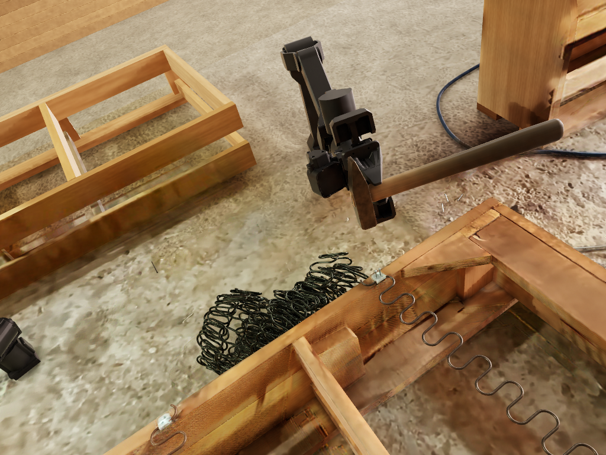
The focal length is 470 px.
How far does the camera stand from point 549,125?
2.161 feet

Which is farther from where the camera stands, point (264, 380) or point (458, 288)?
point (458, 288)

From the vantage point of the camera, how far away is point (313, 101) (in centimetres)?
90.0

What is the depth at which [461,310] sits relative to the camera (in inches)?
35.63

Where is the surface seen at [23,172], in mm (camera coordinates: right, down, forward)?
(-975, -191, 1633)

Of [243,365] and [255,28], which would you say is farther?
[255,28]

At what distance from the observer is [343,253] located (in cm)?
86.5

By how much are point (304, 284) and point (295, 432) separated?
25.7 cm

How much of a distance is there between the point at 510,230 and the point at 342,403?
397 mm

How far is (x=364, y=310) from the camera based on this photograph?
77.9 centimetres

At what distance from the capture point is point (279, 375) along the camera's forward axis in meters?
0.749

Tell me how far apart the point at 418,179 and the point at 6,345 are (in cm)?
90.3

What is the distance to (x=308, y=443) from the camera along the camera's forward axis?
0.795 m

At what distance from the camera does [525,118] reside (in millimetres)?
1203

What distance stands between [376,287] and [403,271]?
0.054 meters

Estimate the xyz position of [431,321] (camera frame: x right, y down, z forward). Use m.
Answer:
(0.247, 0.182, 0.902)

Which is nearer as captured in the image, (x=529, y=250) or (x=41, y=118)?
(x=529, y=250)
